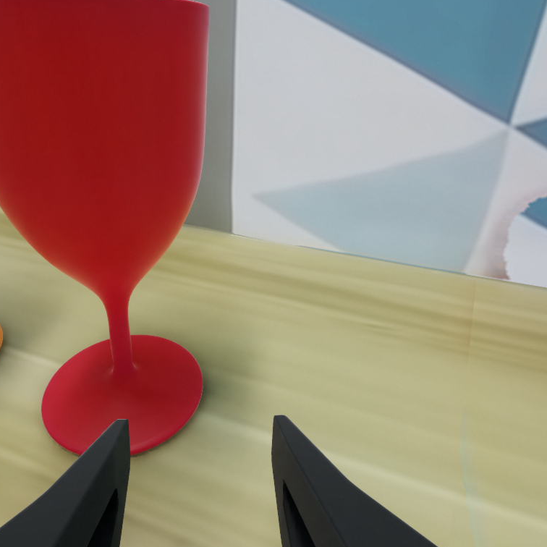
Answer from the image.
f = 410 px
Question: depth from camera for the red wine glass located at (53, 121)
Roughly is fine.
Answer: Roughly 0.10 m.

Question: Of pixel (236, 260) and pixel (134, 481), which lies nearer to the camera?
Answer: Going with pixel (134, 481).

Question: Of pixel (4, 370) and pixel (176, 100), which sits deeper in the scene?
Answer: It would be pixel (4, 370).

Question: So is pixel (39, 37) further from the camera than 0.04 m, would you say? True or false?
Answer: true

